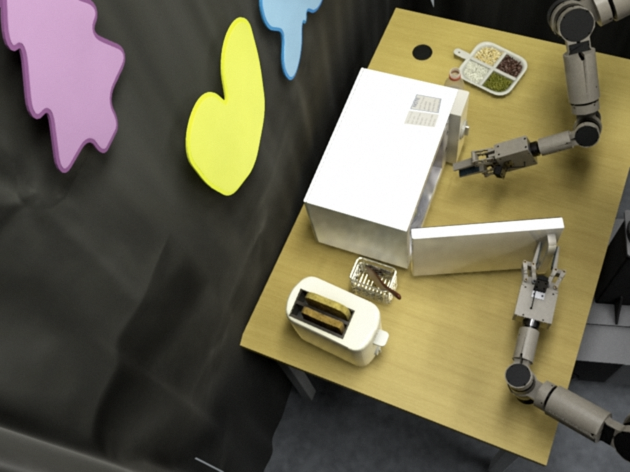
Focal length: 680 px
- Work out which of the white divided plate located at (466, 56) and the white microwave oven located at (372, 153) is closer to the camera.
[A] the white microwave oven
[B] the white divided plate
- A
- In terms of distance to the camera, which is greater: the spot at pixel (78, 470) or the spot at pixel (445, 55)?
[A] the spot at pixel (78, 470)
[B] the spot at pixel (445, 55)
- B
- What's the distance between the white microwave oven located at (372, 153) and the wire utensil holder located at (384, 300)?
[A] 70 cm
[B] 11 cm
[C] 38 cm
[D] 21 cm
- C
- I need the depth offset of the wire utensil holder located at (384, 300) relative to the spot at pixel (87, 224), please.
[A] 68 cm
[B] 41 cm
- A
